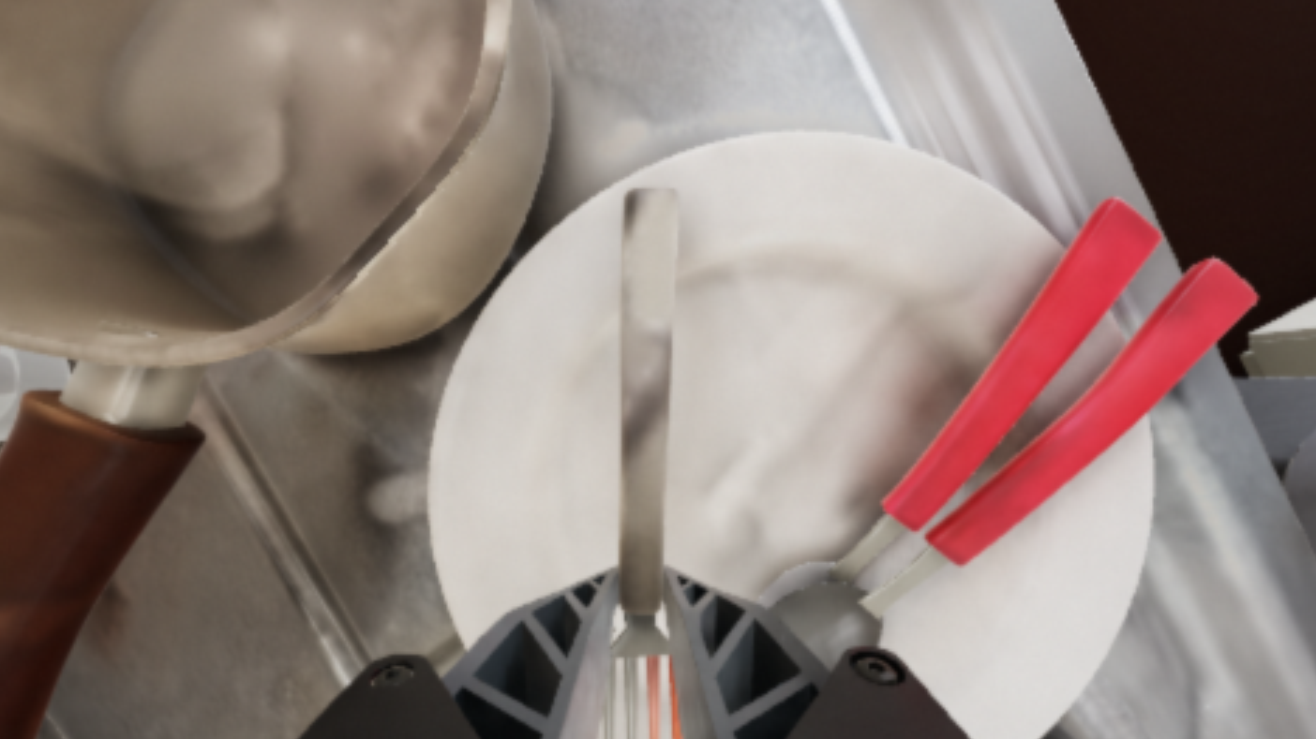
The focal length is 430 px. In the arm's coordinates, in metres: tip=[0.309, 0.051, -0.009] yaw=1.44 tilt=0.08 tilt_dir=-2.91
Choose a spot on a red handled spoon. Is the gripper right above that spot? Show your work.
Red handled spoon: at (1131, 394)
Where the gripper would land: (647, 515)
Offset right in the image: about 0.141 m
Offset up in the image: about 0.048 m
Image right, in the arm's axes = (cos(yaw), sin(yaw)) = (cos(1.44), sin(1.44)) = (0.130, 0.991)
Image up, in the arm's axes = (-sin(yaw), cos(yaw)) = (-0.991, 0.130)
Move = offset right * image right + offset up * image up = 0.141 * (0.130, 0.991) + 0.048 * (-0.991, 0.130) = (-0.029, 0.146) m
Goal = tip + move = (0.309, 0.051) + (-0.029, 0.146) = (0.280, 0.197) m
Distance to move = sqrt((-0.029)^2 + 0.146^2) = 0.149 m
Lined up (within 0.02 m)? 0.149 >= 0.02, so no
